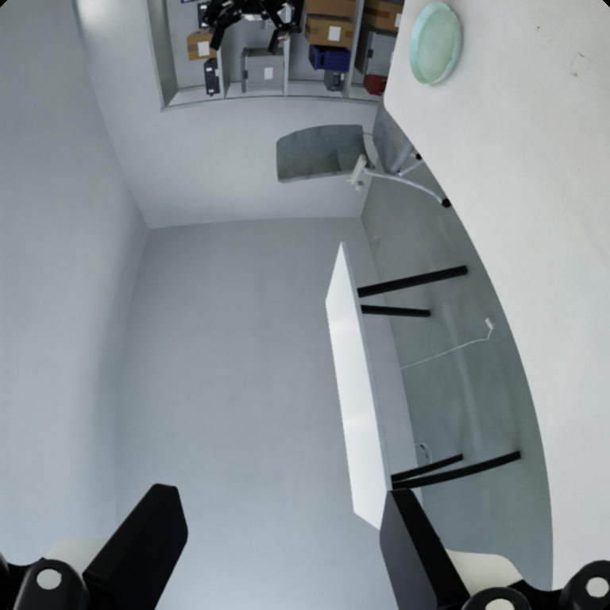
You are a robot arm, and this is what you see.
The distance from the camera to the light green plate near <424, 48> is 0.410 metres.
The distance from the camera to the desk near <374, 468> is 0.998 metres.
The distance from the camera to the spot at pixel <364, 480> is 1.130 metres.
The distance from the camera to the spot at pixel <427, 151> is 0.513 metres.
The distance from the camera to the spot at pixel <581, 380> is 0.215 metres.
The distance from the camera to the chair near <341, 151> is 1.442 metres.
